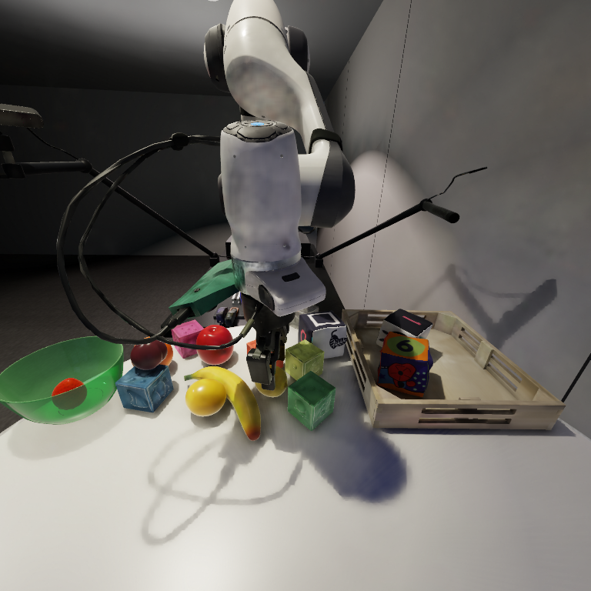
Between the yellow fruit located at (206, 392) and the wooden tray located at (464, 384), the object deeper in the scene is the wooden tray.
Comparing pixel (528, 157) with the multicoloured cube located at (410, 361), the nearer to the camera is the multicoloured cube located at (410, 361).
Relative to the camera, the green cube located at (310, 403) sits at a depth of 0.36 meters.
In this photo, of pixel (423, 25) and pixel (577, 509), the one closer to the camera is pixel (577, 509).
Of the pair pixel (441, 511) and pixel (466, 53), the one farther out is pixel (466, 53).
